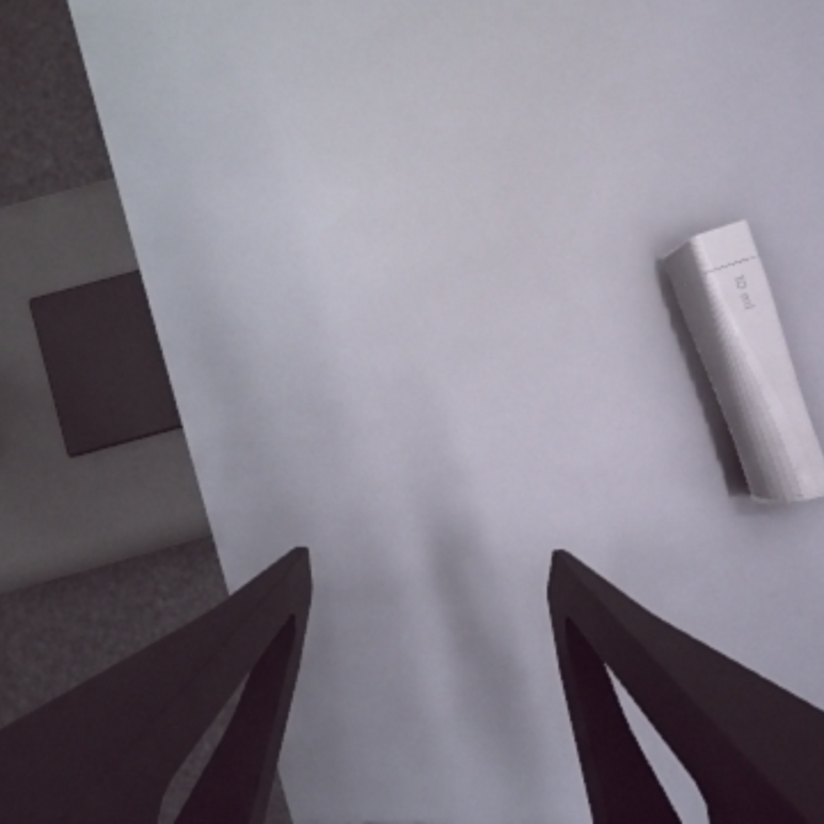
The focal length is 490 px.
Query: Could you work out how far sideways the hand must move to line up with the white tube near (761, 362)? Use a full sentence.
Result: The side offset from the fingertips to the white tube near (761, 362) works out to 10.1 cm right.
Query: What's the approach distance from the fingertips to the white tube near (761, 362)? Use a full sentence.
Result: Only counting the approach direction, the white tube near (761, 362) is forward of the fingertip plane by 5.1 cm.
Query: In this picture, the point at (571, 440) is left of the gripper or right? Use a full sentence.
Result: In the photo, the point at (571, 440) is found to the right of the gripper.
Query: Whether the point at (616, 280) is to the gripper's right. True or false?
Result: true
Query: From the camera, how far is the point at (571, 440)? Use a full sentence.
Result: The z-distance from the camera to the point at (571, 440) is 16.8 cm.
